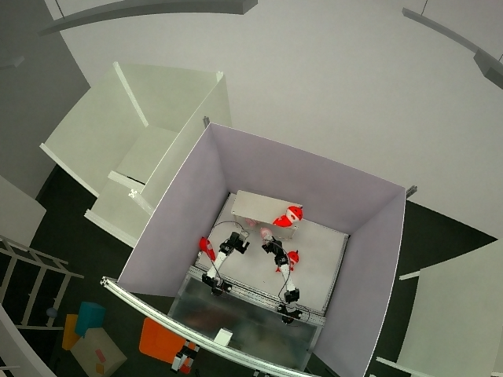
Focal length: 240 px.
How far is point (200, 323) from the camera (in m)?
1.65
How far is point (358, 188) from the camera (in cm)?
134.4
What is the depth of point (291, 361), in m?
1.49
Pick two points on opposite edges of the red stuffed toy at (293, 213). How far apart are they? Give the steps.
Actual size: about 20.7 cm
Endpoints: (281, 226), (301, 206)
Apparent size = sqrt((301 - 281)^2 + (226 - 206)^2) = 28 px
